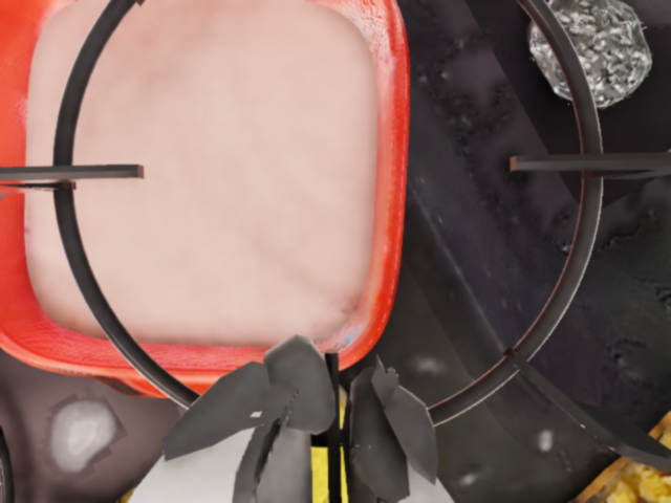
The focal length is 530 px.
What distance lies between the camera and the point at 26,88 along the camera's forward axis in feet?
0.59

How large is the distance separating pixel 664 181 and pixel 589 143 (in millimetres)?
221

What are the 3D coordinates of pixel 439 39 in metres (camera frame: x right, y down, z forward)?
(0.060, -0.121, 0.302)

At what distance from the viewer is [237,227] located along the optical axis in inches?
7.27

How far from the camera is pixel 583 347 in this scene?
10.39 inches

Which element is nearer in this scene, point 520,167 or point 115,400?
point 520,167

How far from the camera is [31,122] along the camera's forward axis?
0.18m

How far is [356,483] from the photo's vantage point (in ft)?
0.33

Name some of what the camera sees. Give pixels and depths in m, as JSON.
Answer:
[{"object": "black stove grate", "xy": [604, 165], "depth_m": 0.101}]

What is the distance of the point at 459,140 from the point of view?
29.8 centimetres

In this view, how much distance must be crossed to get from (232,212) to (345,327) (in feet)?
0.18

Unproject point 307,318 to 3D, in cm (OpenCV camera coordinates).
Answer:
(-1.0, 2.3, 18.6)

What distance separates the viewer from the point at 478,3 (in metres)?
0.30

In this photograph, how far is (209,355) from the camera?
18.1 centimetres

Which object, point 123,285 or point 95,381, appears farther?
point 95,381

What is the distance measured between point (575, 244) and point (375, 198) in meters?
0.07

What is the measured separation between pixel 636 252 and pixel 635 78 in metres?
0.10

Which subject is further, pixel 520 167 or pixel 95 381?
pixel 95 381
